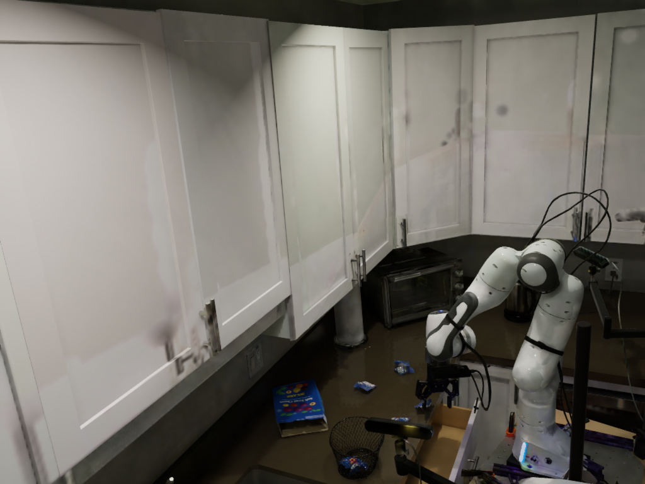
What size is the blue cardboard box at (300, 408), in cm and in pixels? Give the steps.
Real span ≈ 18.1 cm
Endpoints: (275, 414), (323, 403)
Span in the image = √((323 − 275)² + (414 − 403)²) = 49 px
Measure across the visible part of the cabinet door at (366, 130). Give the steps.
Real span ≈ 90.6 cm
Endpoints: (364, 30), (371, 269)
Span in the image = √((371 − 364)² + (269 − 30)²) = 239 px
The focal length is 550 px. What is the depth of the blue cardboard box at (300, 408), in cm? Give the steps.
Depth = focal length × real span / span in the image = 550 × 18.1 / 49 = 203.2 cm
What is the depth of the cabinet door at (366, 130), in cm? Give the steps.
Depth = focal length × real span / span in the image = 550 × 90.6 / 239 = 208.5 cm
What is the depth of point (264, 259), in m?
1.511
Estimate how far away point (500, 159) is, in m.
2.453
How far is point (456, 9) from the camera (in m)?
2.626
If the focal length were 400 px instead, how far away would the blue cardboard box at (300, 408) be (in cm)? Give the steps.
Depth = focal length × real span / span in the image = 400 × 18.1 / 49 = 147.8 cm
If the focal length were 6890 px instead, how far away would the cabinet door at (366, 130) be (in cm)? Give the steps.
Depth = focal length × real span / span in the image = 6890 × 90.6 / 239 = 2611.9 cm
